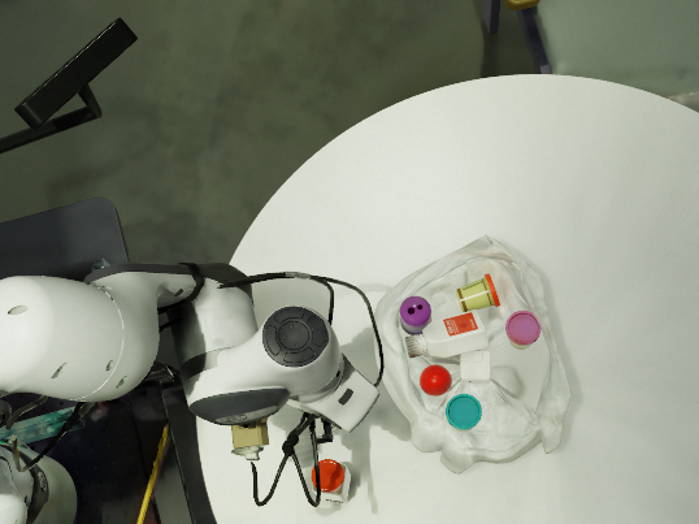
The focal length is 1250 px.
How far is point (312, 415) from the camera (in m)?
1.48
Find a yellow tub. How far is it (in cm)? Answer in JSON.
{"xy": [476, 295], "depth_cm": 179.6}
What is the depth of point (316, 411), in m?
1.46
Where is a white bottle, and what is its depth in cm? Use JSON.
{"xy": [442, 338], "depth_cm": 176.3}
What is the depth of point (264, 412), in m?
1.40
